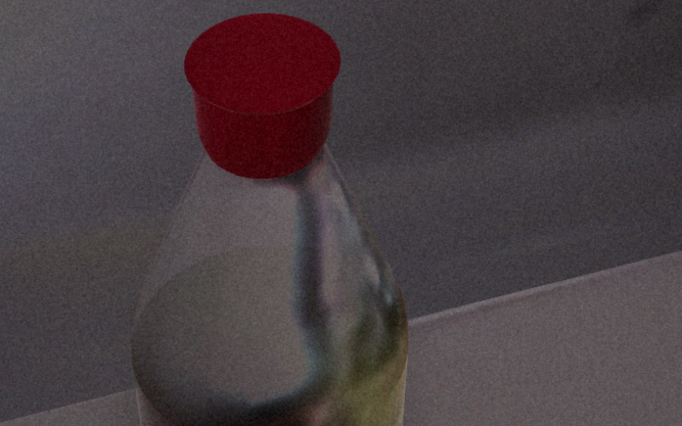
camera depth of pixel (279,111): 44.6 cm
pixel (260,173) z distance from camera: 46.0 cm
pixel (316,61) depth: 45.6 cm
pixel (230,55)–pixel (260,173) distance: 2.7 cm
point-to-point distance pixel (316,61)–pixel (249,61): 1.5 cm
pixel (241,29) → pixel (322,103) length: 2.7 cm
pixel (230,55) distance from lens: 45.8 cm
